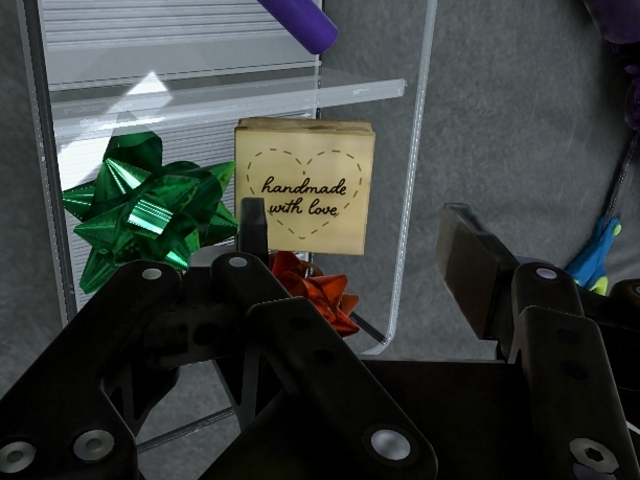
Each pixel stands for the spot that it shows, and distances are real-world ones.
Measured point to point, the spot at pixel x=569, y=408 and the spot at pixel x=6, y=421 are 7.9 cm apart.
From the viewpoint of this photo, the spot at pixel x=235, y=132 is 19.6 cm away.
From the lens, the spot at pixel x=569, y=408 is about 8.5 cm away.
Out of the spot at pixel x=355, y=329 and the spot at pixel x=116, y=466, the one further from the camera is the spot at pixel x=355, y=329.
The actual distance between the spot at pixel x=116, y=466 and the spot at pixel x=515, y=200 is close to 33.1 cm.
